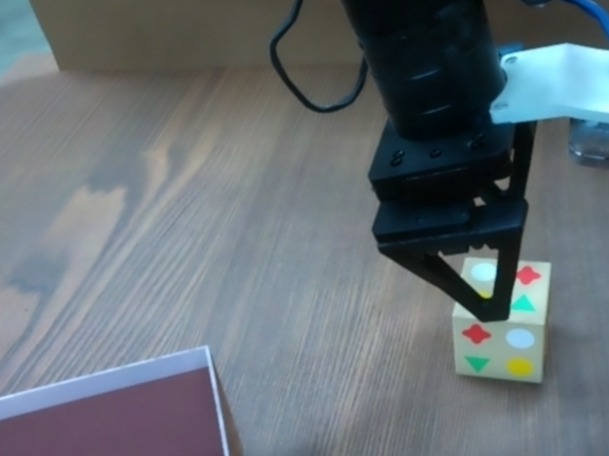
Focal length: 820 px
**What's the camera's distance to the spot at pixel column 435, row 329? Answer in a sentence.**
The spot at pixel column 435, row 329 is at a depth of 509 mm.

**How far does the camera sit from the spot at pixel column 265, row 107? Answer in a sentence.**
Seen from the camera, the spot at pixel column 265, row 107 lies at a depth of 757 mm.

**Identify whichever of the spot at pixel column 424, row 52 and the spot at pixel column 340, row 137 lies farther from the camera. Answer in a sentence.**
Of the spot at pixel column 424, row 52 and the spot at pixel column 340, row 137, the camera is farther from the spot at pixel column 340, row 137.

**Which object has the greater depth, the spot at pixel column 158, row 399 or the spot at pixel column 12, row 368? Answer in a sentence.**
Between the spot at pixel column 158, row 399 and the spot at pixel column 12, row 368, the more distant from the lens is the spot at pixel column 12, row 368.

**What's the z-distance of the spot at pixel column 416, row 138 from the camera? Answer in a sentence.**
The distance between the lens and the spot at pixel column 416, row 138 is 379 mm.

